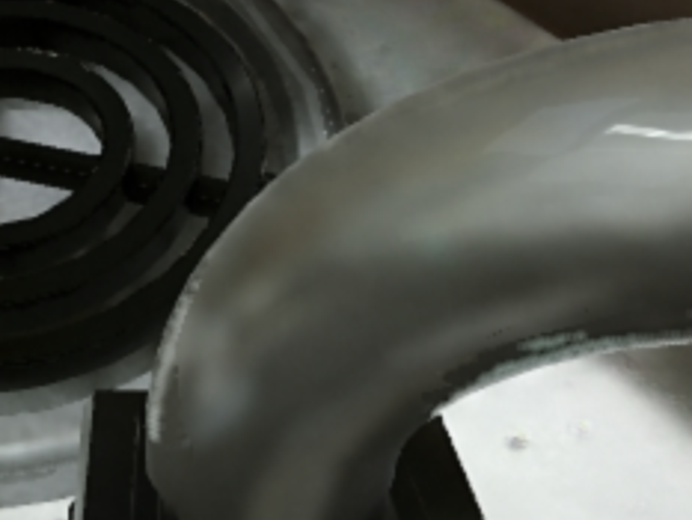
1. What depth would a depth sensor at the camera report for the spot at pixel 550,307?
approximately 4.2 inches
2. Which of these two is further from the camera: the spot at pixel 322,402, the spot at pixel 583,417?
the spot at pixel 583,417
3. So which is further, the spot at pixel 10,69 or the spot at pixel 642,141?
the spot at pixel 10,69
4. Need the farther of the spot at pixel 152,209 and the spot at pixel 215,494 from the camera.
the spot at pixel 152,209
5. What distance separates the spot at pixel 583,417 from the spot at pixel 642,141?
approximately 8.5 inches
6. How far does the spot at pixel 152,209 sit from the spot at pixel 215,494?
approximately 7.3 inches
